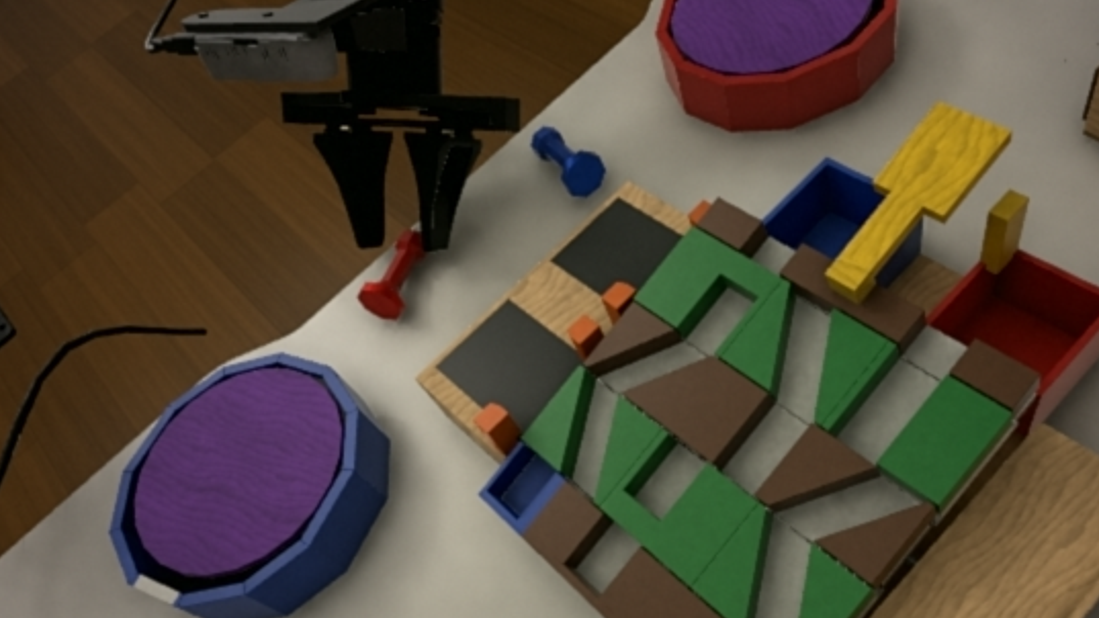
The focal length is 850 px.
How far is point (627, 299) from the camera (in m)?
0.420
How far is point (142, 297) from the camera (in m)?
1.783
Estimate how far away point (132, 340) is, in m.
1.727
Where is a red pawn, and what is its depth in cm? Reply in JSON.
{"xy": [383, 303], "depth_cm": 53.1}
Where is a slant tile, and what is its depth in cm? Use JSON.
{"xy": [766, 586], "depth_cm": 36.1}
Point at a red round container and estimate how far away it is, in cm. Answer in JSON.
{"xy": [856, 74], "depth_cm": 51.7}
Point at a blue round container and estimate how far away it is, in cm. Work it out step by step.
Location: (211, 598)
Endpoints: (184, 610), (323, 364)
Size in pixels = √((323 − 184)² + (610 − 364)²) = 283 px
Actual size ≈ 15.0 cm
Distance = focal length × actual size / size in pixels = 850 × 15.0 / 283 = 45.1 cm
